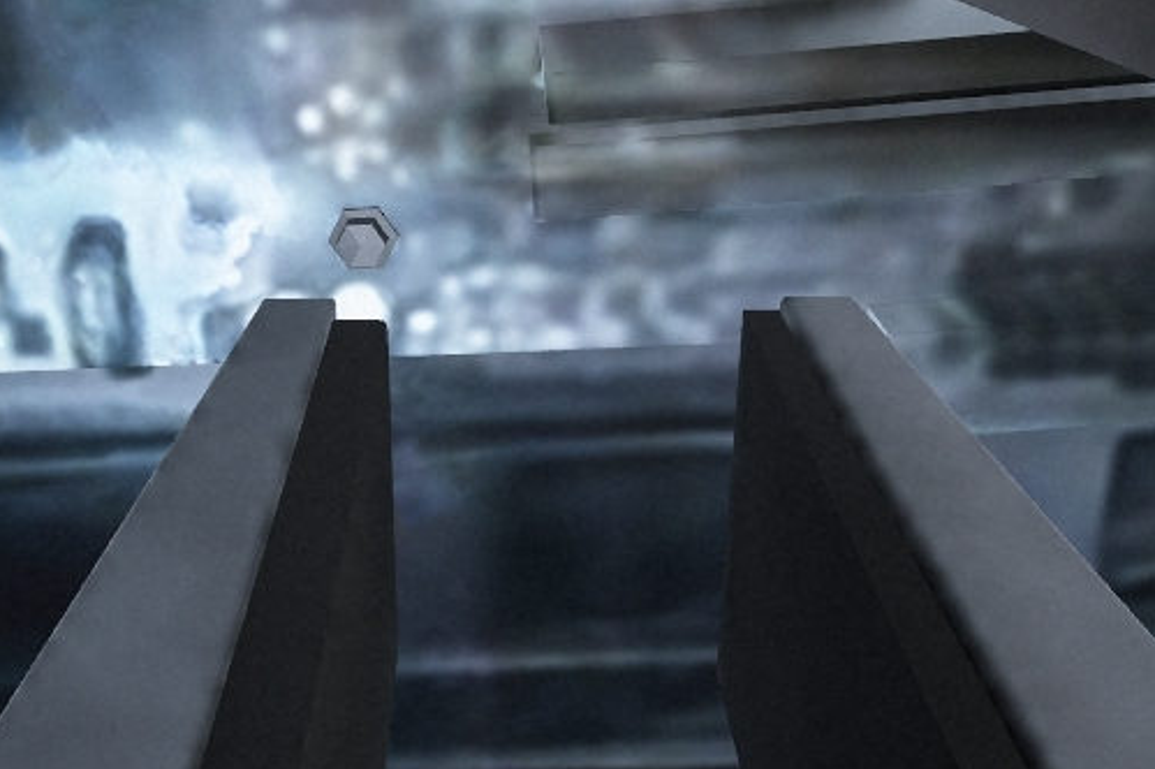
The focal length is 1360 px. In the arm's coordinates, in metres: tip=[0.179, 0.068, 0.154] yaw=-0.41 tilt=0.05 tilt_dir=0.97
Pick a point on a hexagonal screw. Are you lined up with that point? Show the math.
Hexagonal screw: pixel (357, 251)
Where the gripper would land: (522, 207)
Offset right in the picture ≈ -0.018 m
Offset up in the picture ≈ -0.004 m
Picture right, in the arm's axes = (cos(yaw), sin(yaw)) = (cos(-0.41), sin(-0.41)) = (0.917, -0.399)
Picture up, in the arm's axes = (-sin(yaw), cos(yaw)) = (0.399, 0.917)
Move = offset right × picture right + offset up × picture up = -0.018 × (0.917, -0.399) + (-0.004) × (0.399, 0.917) = (-0.018, 0.004) m
Target = tip + move = (0.179, 0.068) + (-0.018, 0.004) = (0.161, 0.072) m
Length of the move = √((-0.018)² + 0.004²) = 0.018 m
Lined up (within 0.02 m)? 0.018 < 0.02, so yes
